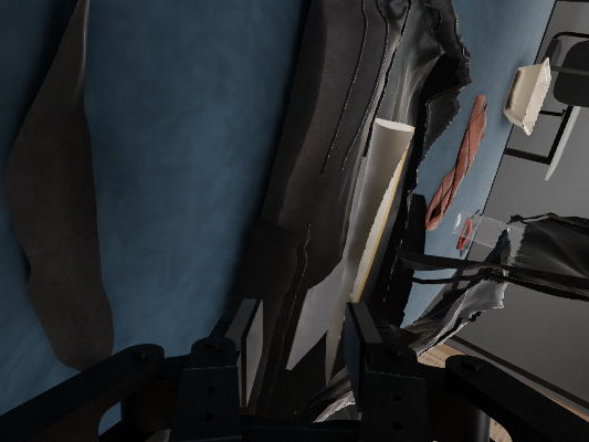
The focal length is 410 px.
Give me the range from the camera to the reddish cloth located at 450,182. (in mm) I'd say 647 mm.
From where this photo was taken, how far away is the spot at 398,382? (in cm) Roughly 8.6 cm from the viewpoint.
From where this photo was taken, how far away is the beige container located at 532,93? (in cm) About 76.1 cm.
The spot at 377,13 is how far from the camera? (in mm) That's 234 mm.
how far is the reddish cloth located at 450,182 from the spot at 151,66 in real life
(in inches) Approximately 22.4 in.
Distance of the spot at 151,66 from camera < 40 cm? yes
